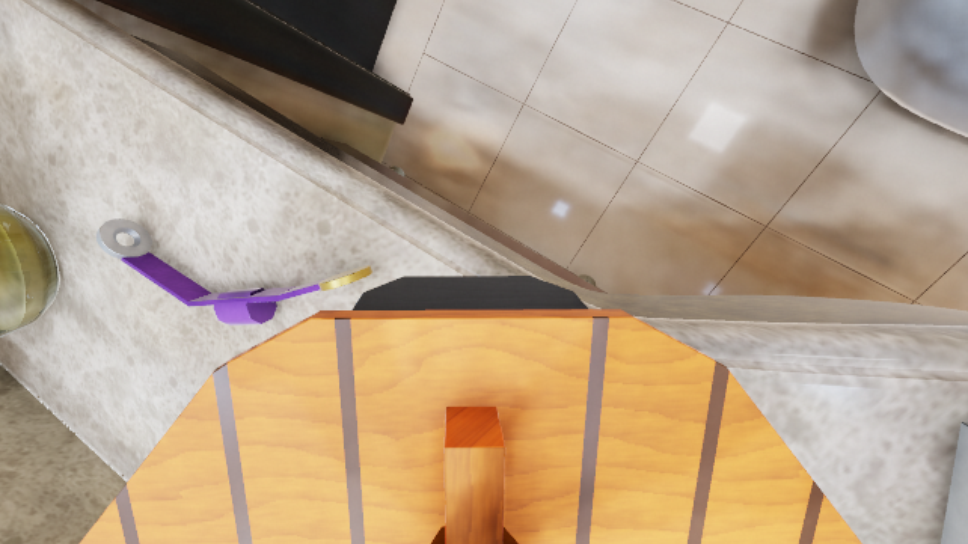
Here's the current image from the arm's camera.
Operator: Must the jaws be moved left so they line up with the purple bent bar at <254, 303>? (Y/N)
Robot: Y
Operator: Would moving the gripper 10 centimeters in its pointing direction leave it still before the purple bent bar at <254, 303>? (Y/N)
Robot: Y
